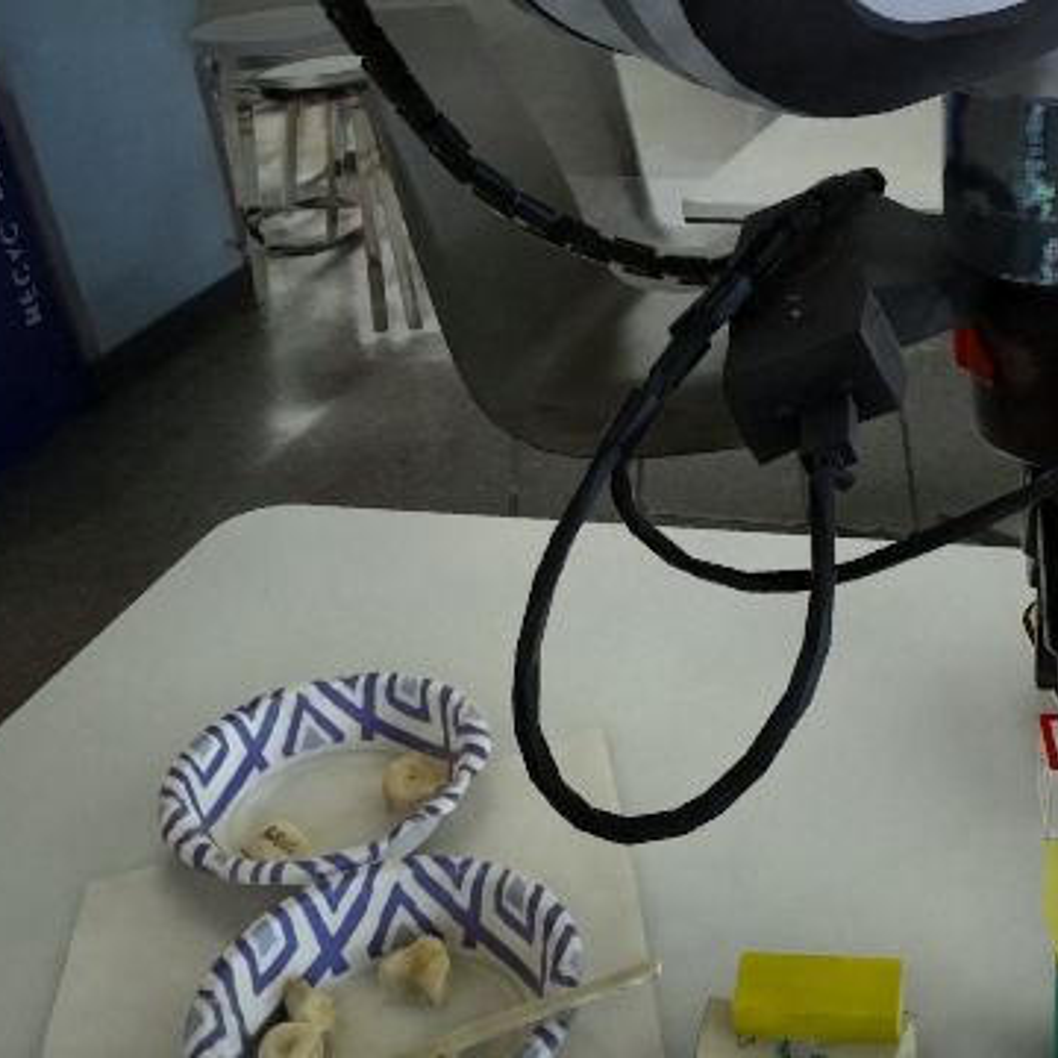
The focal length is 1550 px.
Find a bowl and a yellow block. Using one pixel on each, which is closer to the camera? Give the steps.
Bowl: at (233, 783), depth ≈ 74.2 cm
Yellow block: at (818, 985), depth ≈ 56.3 cm
Compare the depths: 56.3 < 74.2
Closer to the camera: yellow block
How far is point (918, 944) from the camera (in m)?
0.640
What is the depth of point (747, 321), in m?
0.393
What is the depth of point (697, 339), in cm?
38.3
